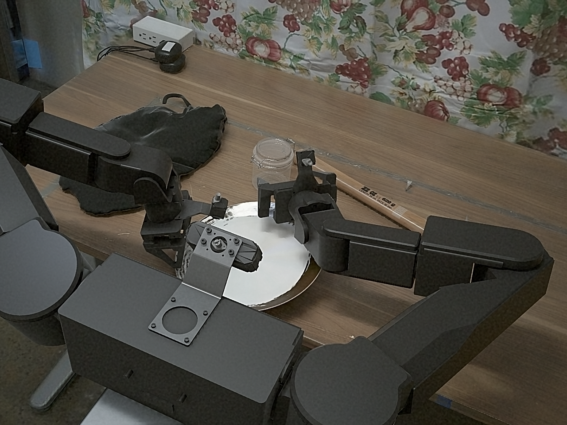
Question: Which is closer to the camera if you compare the black adapter at <164, 52> and the clear container at <276, 163>?
Answer: The clear container.

Question: The white power strip box at <153, 34> is how far from the camera?
Answer: About 1.6 m.

Question: Between the clear container at <276, 163> and pixel <557, 153>, how far is it?
Answer: About 0.7 m.

Question: checking depth order, pixel <557, 153> or pixel <419, 415> nearer the camera?
Answer: Pixel <557, 153>.

Question: Between pixel <71, 105> and pixel <469, 336>, what's closest to the camera?
Answer: Pixel <469, 336>.

Question: Hey, which is nearer the camera, pixel <308, 418> or pixel <553, 133>?
Answer: Pixel <308, 418>.

Question: I want to know how far pixel <338, 148> is from the camera.
Answer: About 1.4 m.

